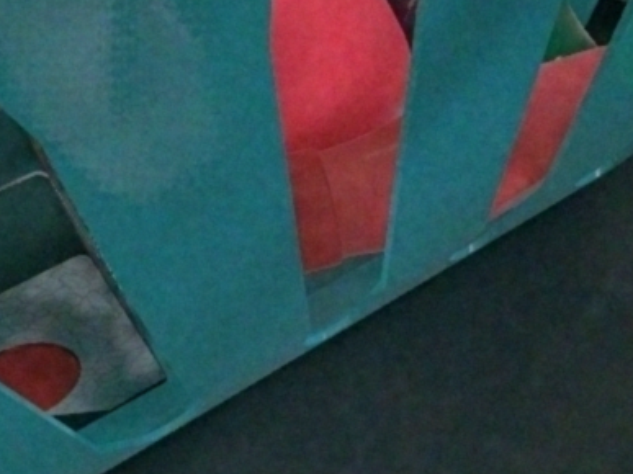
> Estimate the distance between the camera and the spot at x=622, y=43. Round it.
8cm
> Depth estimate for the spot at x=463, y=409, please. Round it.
11cm
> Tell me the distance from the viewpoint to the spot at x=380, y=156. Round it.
10cm
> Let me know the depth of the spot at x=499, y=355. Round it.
11cm
